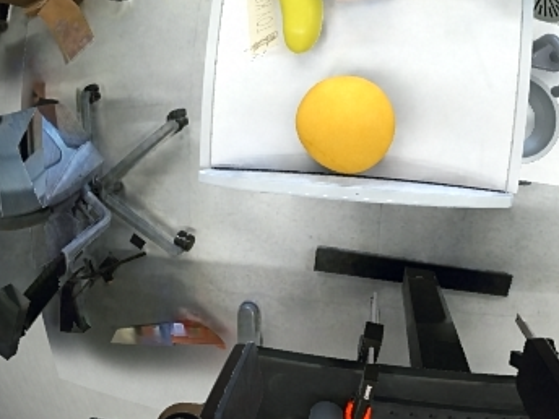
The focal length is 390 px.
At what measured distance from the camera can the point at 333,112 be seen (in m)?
0.229

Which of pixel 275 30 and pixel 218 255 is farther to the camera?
pixel 218 255

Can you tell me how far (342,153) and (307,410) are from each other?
0.382 m

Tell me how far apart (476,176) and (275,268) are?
988mm

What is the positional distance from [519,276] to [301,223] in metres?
0.693

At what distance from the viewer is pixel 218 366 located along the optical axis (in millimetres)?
1353

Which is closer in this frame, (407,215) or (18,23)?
(407,215)

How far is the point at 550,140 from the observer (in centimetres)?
56.1

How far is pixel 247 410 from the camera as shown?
0.104m

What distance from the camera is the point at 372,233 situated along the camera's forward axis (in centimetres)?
111.8

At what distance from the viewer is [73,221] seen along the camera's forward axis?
36.01 inches

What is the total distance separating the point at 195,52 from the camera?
116.5 centimetres

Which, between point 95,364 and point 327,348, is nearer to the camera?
point 327,348

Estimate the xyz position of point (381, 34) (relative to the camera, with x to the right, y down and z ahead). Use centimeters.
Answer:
(7.0, -13.3, 26.9)

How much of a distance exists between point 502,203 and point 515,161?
38 mm

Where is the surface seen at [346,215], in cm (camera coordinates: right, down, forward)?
(19.6, 1.6, 113.0)

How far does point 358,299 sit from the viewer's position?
45.93 inches
